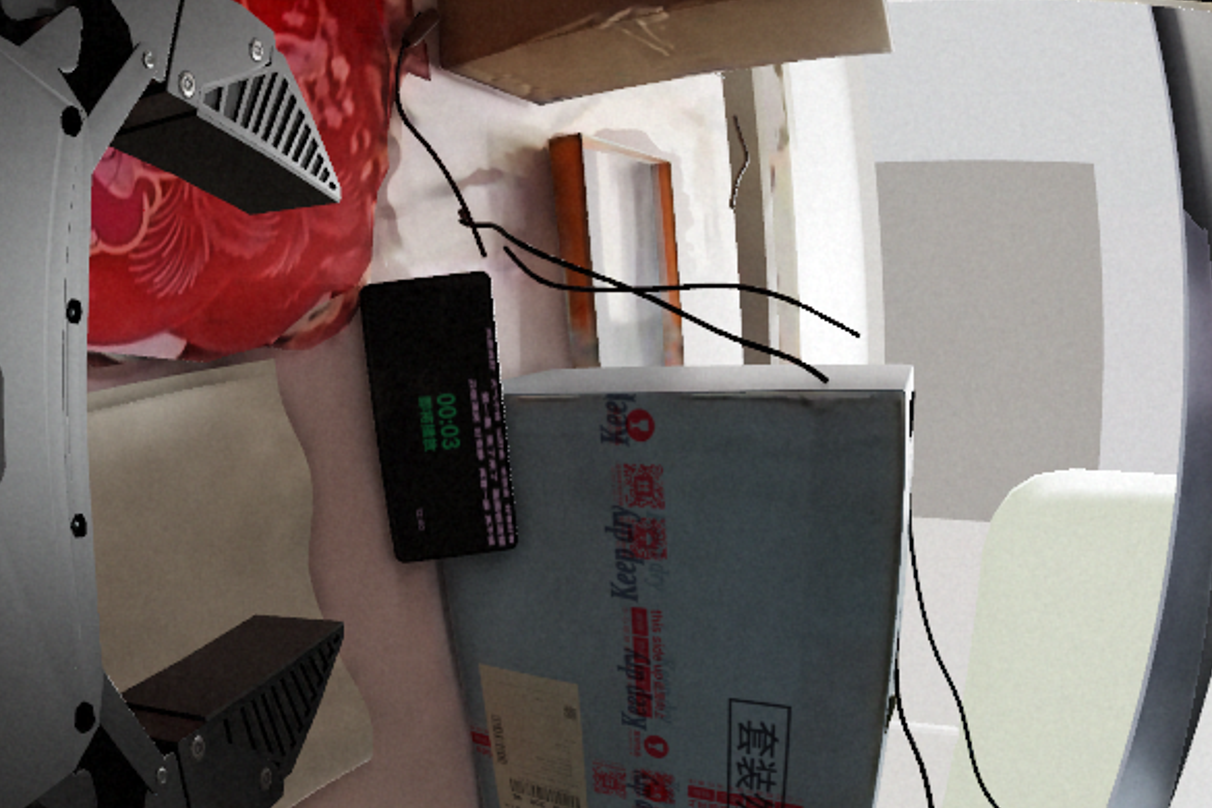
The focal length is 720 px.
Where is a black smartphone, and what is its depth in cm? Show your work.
Location: (456, 475)
Opposite edges: (423, 277), (454, 556)
Span in pixels = sqrt((454 - 423)**2 + (556 - 277)**2) = 281 px
Physical span ~ 15.4 cm
Distance = focal length * physical span / span in pixels = 720 * 15.4 / 281 = 39.5 cm
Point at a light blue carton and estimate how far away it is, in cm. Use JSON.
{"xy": [620, 653], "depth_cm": 39.3}
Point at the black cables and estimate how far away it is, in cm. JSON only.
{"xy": [417, 27], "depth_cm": 35.6}
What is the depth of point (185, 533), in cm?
26.8
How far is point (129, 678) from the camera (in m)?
0.241
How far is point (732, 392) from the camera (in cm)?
32.7
